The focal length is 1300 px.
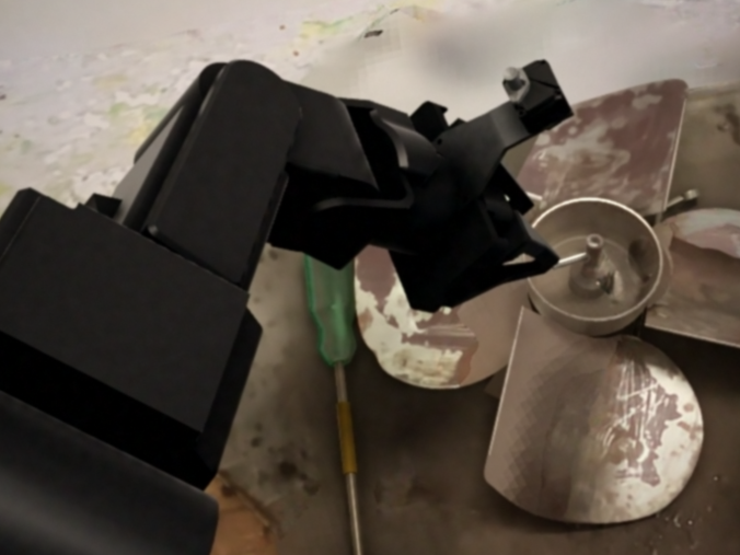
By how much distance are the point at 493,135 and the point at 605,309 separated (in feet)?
0.688

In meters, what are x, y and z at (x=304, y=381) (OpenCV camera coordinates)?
(-0.043, 0.069, 0.865)

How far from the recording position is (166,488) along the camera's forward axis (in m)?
0.402

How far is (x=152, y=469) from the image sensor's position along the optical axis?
413 mm

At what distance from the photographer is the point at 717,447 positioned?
2.657ft

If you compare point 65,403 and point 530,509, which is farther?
point 530,509

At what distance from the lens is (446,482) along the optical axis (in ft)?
2.685

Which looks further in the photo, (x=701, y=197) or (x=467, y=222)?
(x=701, y=197)

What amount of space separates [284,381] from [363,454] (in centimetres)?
7.7

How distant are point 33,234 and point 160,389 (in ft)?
0.234

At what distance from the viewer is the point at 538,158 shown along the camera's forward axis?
922 mm

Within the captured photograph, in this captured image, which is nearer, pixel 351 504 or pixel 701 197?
pixel 351 504

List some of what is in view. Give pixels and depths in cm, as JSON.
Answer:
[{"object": "green screwdriver", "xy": [330, 321], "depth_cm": 85.9}]

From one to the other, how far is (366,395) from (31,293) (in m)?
0.445

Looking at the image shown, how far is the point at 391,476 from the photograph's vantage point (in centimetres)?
82.4

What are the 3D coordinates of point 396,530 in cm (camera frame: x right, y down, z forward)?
(1.7, 15.6, 80.6)

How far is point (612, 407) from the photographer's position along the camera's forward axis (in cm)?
81.5

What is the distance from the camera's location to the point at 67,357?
1.374ft
